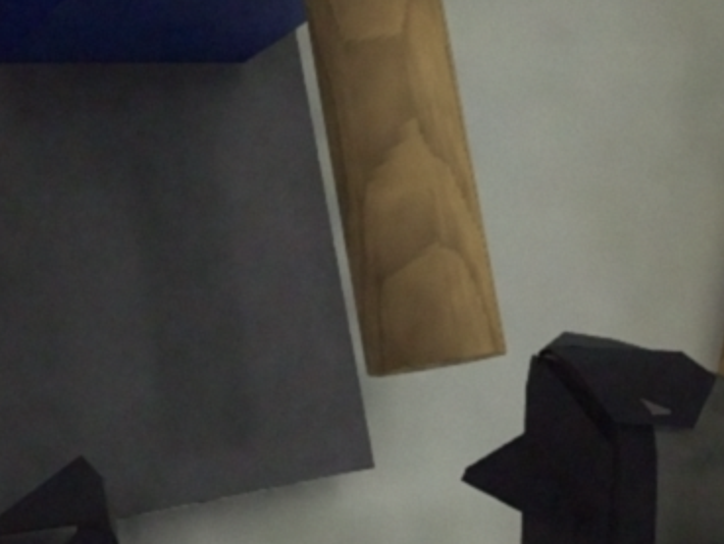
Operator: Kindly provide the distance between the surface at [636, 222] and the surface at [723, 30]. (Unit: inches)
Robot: About 2.2 in.
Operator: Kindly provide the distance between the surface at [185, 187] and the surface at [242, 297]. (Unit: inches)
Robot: About 0.7 in.
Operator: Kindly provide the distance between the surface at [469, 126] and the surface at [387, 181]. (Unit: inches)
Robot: About 4.1 in.
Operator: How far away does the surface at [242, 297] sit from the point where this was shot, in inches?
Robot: It's roughly 8.5 in from the lens.
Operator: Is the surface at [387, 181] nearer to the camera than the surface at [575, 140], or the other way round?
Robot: The surface at [387, 181] is nearer.
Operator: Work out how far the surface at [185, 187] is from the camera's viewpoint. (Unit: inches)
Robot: Around 8.4 in.
